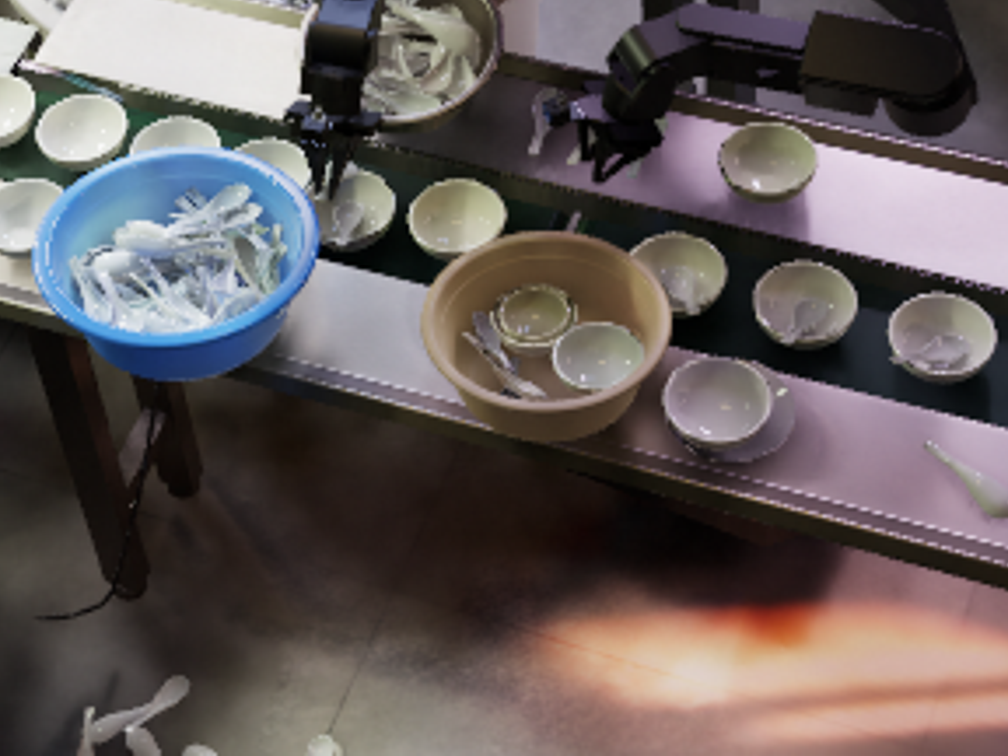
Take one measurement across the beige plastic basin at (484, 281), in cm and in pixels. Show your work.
True span ≈ 26.0 cm
Edges: (469, 250), (625, 407)
Apparent span = √((625 − 469)² + (407 − 250)²) = 221 px
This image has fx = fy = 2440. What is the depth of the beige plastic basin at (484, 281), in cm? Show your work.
Distance = focal length × true span / apparent span = 2440 × 26.0 / 221 = 287.1 cm
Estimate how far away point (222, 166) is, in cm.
292.6
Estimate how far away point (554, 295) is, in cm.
280.8
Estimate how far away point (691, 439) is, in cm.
265.4
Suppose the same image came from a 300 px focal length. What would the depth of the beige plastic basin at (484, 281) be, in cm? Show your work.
Distance = focal length × true span / apparent span = 300 × 26.0 / 221 = 35.3 cm
